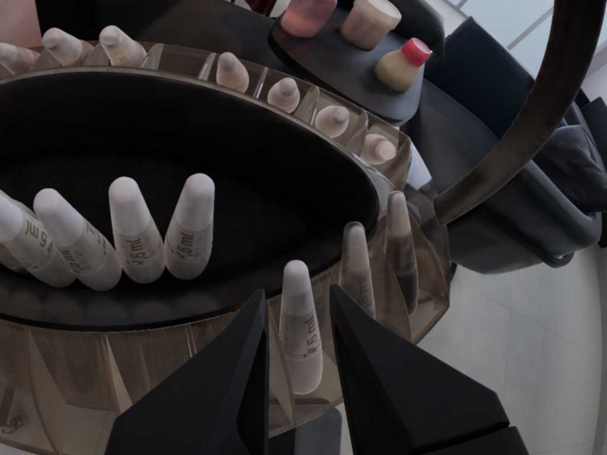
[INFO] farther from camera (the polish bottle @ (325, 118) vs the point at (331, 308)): The polish bottle @ (325, 118)
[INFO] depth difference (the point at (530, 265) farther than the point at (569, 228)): 206 mm
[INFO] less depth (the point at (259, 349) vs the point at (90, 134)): The point at (259, 349)
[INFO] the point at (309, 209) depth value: 203 mm
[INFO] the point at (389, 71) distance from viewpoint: 429 mm
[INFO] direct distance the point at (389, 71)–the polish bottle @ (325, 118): 331 mm
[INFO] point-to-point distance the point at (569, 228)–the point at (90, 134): 717 mm
